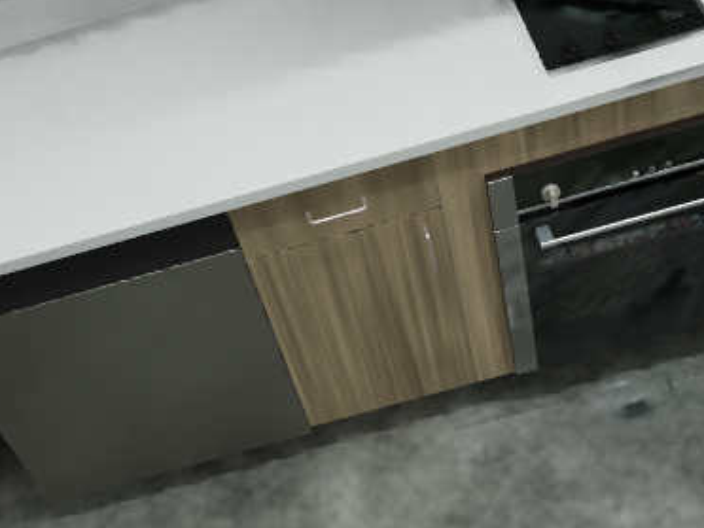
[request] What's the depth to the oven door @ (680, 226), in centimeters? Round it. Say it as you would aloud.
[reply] two hundred forty-six centimetres
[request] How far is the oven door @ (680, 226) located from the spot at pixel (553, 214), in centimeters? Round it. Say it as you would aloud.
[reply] twenty-seven centimetres
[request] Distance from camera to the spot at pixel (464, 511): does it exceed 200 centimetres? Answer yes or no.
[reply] yes
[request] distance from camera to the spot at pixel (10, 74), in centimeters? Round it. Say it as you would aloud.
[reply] two hundred fifty-two centimetres
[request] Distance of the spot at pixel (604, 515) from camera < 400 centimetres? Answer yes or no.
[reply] yes
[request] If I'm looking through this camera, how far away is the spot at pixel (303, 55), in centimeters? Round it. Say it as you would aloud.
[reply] two hundred thirty-eight centimetres
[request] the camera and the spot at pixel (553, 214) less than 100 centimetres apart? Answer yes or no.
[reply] no
